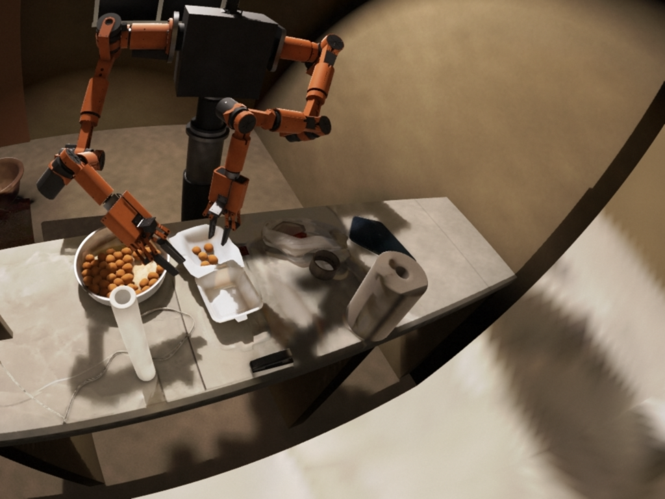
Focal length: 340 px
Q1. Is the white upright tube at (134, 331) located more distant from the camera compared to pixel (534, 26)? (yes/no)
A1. No

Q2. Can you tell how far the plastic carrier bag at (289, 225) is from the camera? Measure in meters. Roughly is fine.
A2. 1.09 metres

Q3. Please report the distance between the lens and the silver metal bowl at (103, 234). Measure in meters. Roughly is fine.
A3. 0.81 metres

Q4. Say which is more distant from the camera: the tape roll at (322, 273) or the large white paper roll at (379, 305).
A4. The tape roll

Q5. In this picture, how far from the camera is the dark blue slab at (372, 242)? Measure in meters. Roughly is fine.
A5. 1.20 metres

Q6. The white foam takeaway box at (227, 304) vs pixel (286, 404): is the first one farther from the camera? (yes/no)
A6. No

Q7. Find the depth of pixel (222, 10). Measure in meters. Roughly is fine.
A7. 0.83 metres

